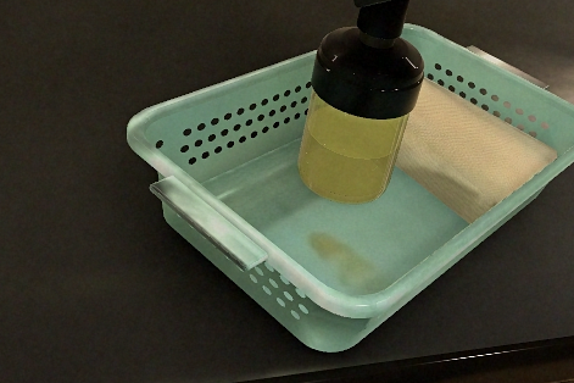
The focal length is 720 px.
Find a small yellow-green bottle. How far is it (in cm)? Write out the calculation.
Position in the image: (327, 162)
Edge pixels: (302, 139), (394, 163)
Size in the image = sqrt((394 - 302)^2 + (163 - 139)^2) = 95 px
Real size: about 5.9 cm
Depth = focal length * real size / size in the image = 720 * 5.9 / 95 = 44.7 cm
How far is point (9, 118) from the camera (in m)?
0.467
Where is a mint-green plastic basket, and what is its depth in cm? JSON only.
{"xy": [265, 231], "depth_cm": 41.7}
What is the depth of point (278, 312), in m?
0.359
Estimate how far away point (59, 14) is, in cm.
59.8
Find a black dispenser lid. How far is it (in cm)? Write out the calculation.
Position in the image: (393, 70)
Edge pixels: (312, 76), (419, 53)
Size in the image = sqrt((419 - 312)^2 + (76 - 53)^2) = 109 px
Real size: about 6.4 cm
Depth = focal length * real size / size in the image = 720 * 6.4 / 109 = 42.3 cm
